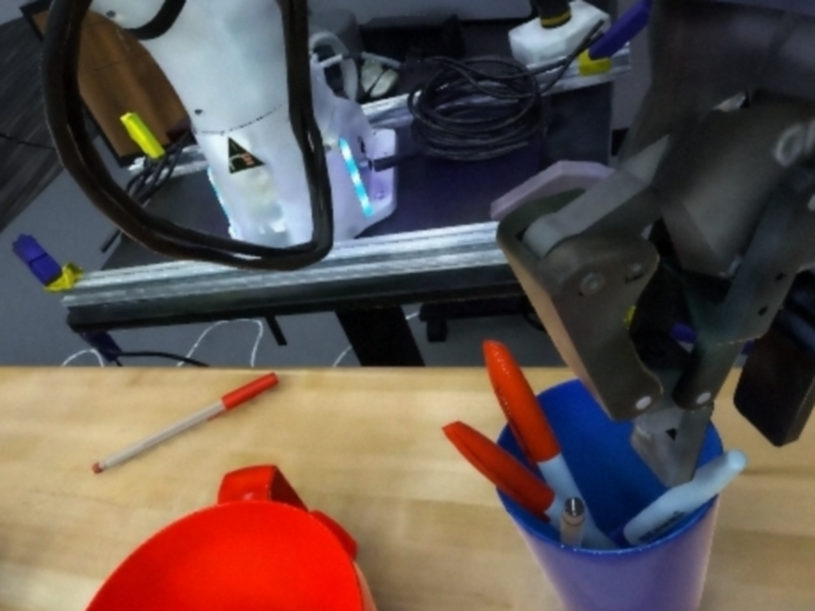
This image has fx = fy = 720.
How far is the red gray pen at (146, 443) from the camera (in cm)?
50.9
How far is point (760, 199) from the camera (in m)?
0.148
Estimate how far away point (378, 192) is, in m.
0.707
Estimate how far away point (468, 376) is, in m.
0.454
